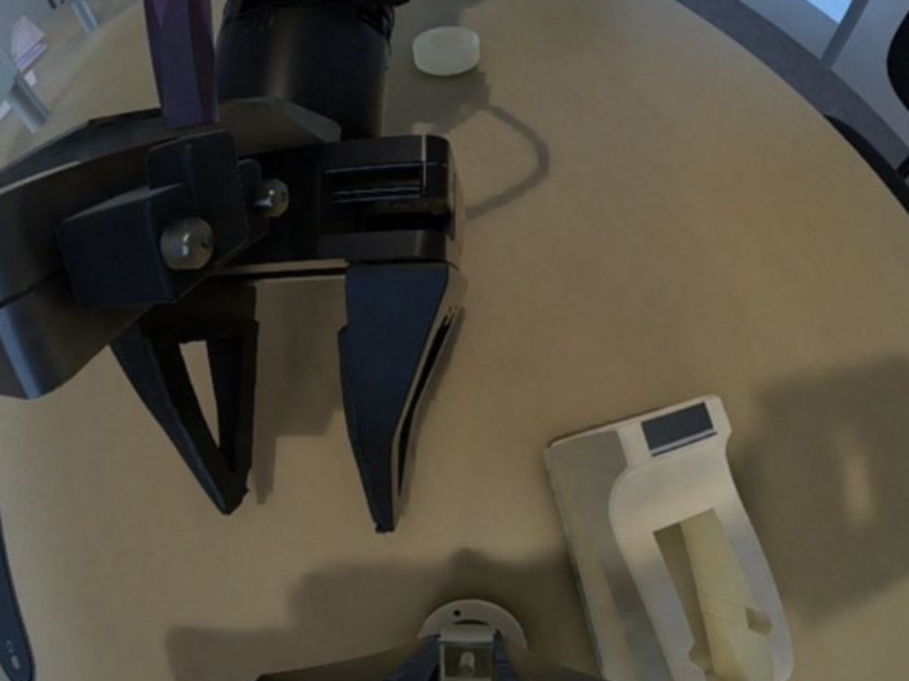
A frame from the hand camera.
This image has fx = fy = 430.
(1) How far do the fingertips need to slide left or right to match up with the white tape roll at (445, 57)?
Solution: left: 0.020 metres
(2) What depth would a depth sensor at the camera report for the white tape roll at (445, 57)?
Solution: 0.229 metres
